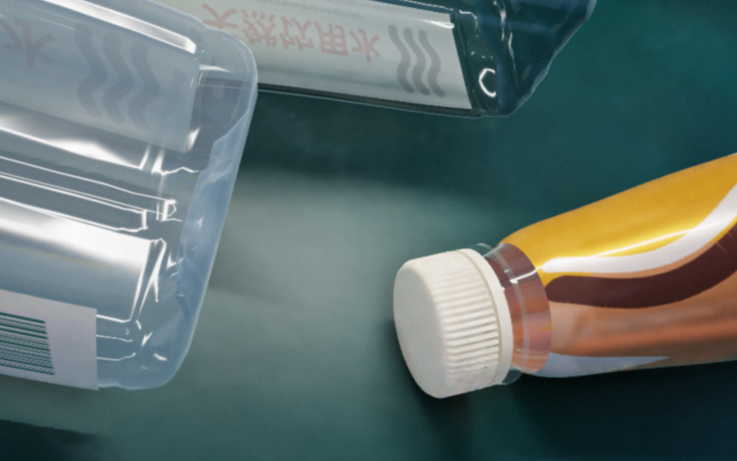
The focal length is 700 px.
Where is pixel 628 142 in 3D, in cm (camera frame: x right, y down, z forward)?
(8.5, -2.8, 22.5)

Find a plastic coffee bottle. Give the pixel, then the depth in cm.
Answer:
(602,302), 14.1 cm

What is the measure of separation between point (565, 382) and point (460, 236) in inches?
1.81

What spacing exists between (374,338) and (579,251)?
0.165 ft

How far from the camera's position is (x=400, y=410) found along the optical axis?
155 mm

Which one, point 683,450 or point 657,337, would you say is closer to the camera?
point 657,337

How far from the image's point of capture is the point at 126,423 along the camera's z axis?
5.37 inches

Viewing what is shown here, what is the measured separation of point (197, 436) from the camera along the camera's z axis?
139 mm

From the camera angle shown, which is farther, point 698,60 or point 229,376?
point 698,60

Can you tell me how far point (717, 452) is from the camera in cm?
17.6

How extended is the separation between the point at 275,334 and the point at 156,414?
2.9 centimetres

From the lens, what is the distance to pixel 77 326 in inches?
4.01

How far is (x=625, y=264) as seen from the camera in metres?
0.144

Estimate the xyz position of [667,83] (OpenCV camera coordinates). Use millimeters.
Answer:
(108, -53, 247)

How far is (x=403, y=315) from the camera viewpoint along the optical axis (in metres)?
0.154

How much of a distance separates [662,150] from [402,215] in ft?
0.339

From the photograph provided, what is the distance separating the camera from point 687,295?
145 millimetres

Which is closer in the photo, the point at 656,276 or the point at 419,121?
the point at 656,276
